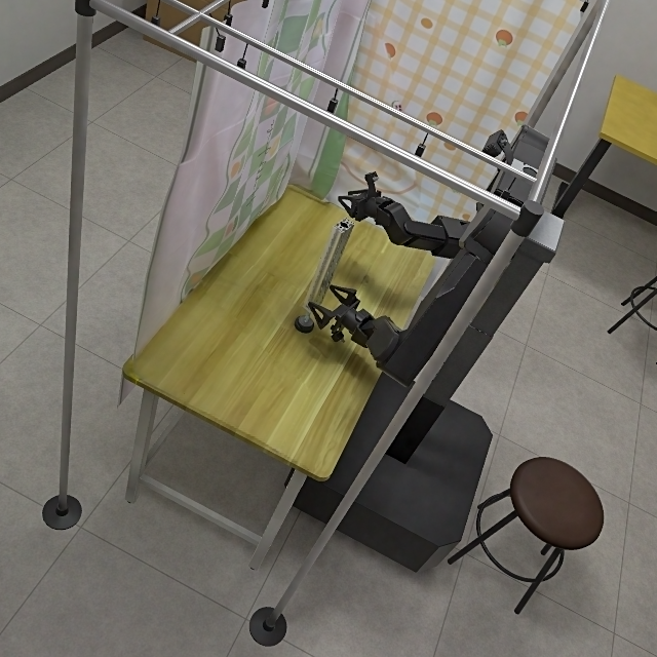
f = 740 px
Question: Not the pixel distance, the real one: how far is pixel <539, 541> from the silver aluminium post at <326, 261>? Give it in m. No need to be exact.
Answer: Approx. 1.5 metres.

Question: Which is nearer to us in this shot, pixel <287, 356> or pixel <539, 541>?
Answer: Pixel <287, 356>.

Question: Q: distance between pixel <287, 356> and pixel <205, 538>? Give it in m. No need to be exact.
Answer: Approx. 0.8 metres.

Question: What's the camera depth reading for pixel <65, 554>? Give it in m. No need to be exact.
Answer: Approx. 2.3 metres.

